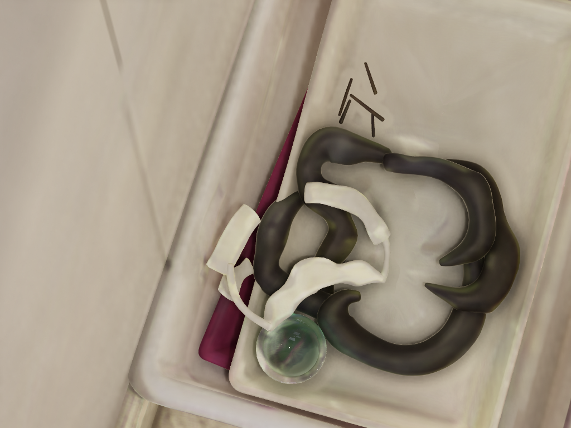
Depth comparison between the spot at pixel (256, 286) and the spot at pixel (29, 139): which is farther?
spot at pixel (256, 286)
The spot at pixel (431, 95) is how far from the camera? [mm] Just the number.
1106
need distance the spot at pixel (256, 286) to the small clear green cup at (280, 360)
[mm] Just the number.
39
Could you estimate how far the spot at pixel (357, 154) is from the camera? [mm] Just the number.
1091
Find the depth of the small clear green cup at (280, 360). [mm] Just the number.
1089
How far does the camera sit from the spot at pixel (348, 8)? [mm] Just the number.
1108
